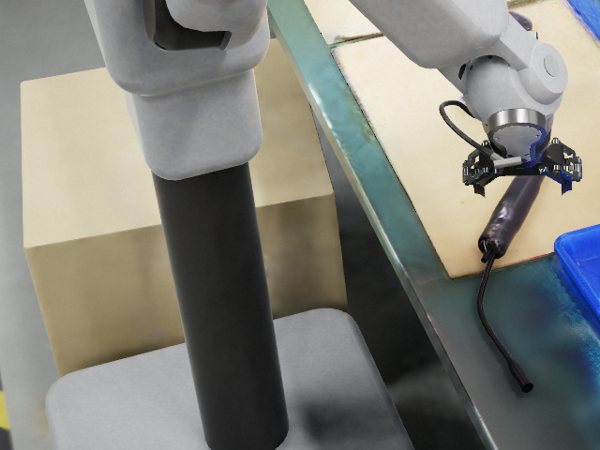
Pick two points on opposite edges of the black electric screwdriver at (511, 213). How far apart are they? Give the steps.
Actual size ≈ 3.9 cm
Edges: (496, 205), (524, 220)
Apparent size = √((524 - 496)² + (220 - 205)²) = 32 px
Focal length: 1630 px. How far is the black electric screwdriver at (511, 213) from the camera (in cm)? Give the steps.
Depth = focal length · actual size / apparent size = 1630 · 3.9 / 32 = 198.7 cm
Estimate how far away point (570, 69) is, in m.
2.266
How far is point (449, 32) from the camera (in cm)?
154.3
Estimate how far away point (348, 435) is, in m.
2.444
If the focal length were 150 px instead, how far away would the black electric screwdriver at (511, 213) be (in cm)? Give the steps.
Depth = focal length · actual size / apparent size = 150 · 3.9 / 32 = 18.3 cm
